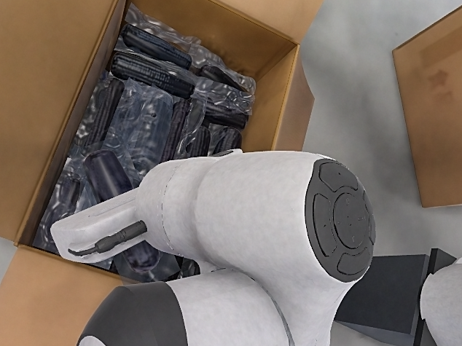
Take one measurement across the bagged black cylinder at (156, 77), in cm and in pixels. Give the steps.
Actual span ≈ 14.6 cm
Edges: (113, 56), (190, 95)
Span in the image = sqrt((190 - 113)^2 + (95 - 56)^2) = 86 px
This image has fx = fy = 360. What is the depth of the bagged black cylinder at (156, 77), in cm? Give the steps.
Distance from the camera = focal length * actual span / span in the image = 360 * 14.6 / 86 = 61.1 cm
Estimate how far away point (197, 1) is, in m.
0.566
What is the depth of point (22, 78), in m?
0.387
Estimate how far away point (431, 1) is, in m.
1.036
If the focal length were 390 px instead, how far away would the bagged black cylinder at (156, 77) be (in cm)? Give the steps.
Distance from the camera = focal length * actual span / span in the image = 390 * 14.6 / 86 = 66.2 cm
